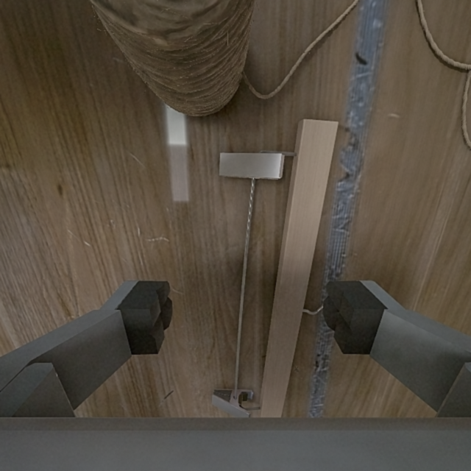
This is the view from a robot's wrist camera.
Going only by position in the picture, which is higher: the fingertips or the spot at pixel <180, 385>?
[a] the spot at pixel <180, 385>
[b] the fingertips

b

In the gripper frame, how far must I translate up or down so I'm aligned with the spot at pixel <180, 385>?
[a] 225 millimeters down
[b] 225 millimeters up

a

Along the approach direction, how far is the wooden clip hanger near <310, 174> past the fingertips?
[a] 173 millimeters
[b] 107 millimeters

b

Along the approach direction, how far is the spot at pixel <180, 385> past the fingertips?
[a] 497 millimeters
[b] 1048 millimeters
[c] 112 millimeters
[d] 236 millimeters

c

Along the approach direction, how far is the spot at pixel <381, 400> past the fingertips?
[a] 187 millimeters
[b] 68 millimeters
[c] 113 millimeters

c

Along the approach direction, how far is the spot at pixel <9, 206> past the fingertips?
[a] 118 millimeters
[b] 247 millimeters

a

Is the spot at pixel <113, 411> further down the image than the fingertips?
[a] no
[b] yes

b

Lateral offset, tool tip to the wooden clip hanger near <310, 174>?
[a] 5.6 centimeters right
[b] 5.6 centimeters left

a

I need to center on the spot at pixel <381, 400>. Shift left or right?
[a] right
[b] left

a

